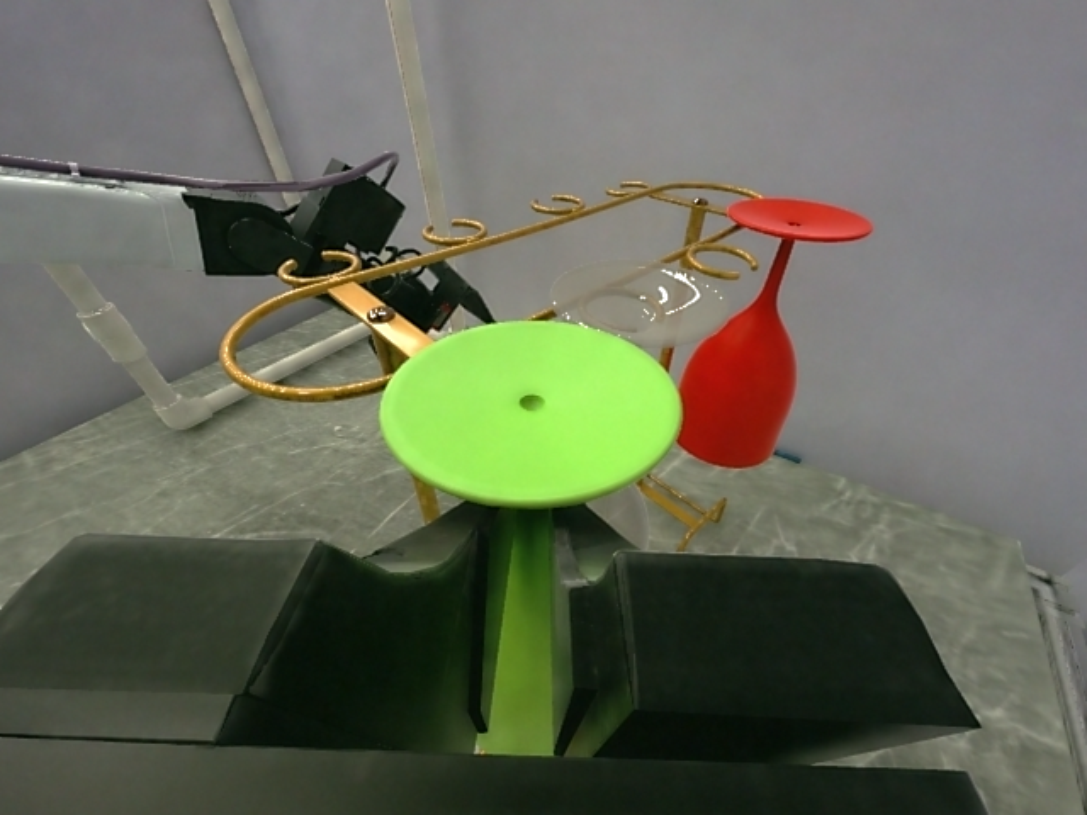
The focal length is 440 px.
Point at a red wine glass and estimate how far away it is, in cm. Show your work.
Position in the image: (743, 427)
Edge pixels: (693, 456), (808, 200)
Size in pixels = √((808 − 693)² + (456 − 200)²) = 281 px
Physical size ≈ 18.0 cm
Depth = focal length × physical size / size in pixels = 440 × 18.0 / 281 = 28.2 cm
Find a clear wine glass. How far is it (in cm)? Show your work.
Position in the image: (666, 306)
Edge pixels: (552, 304), (729, 304)
Size in pixels = 729 − 552 = 177 px
Physical size ≈ 6.4 cm
Depth = focal length × physical size / size in pixels = 440 × 6.4 / 177 = 15.9 cm
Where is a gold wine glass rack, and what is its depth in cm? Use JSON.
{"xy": [355, 299], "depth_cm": 17.9}
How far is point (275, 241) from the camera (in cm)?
34.8
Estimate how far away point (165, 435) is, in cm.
61.3
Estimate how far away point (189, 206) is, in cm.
31.2
